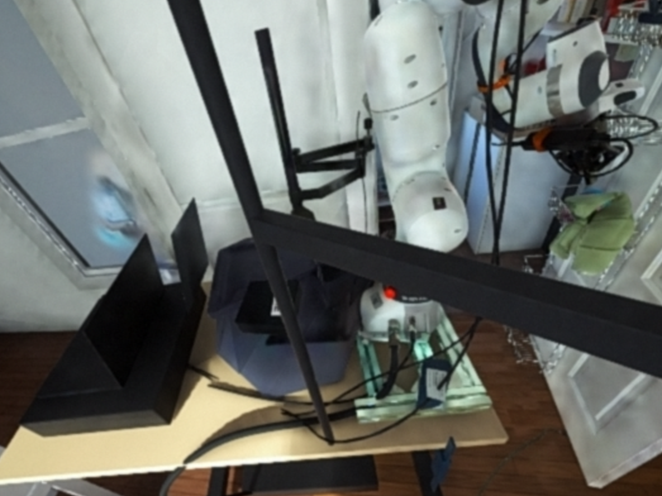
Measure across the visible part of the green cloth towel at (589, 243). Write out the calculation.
Actual size: about 24.1 cm
Edges: (579, 274), (607, 192)
Size in the image = sqrt((607 - 579)^2 + (274 - 192)^2) = 87 px
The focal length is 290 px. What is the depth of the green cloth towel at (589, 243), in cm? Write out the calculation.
Depth = focal length * actual size / size in the image = 290 * 24.1 / 87 = 80.3 cm
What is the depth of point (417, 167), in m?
0.531
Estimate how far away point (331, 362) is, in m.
0.739
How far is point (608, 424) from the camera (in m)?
0.949
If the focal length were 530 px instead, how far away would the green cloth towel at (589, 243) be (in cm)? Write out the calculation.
Depth = focal length * actual size / size in the image = 530 * 24.1 / 87 = 146.8 cm
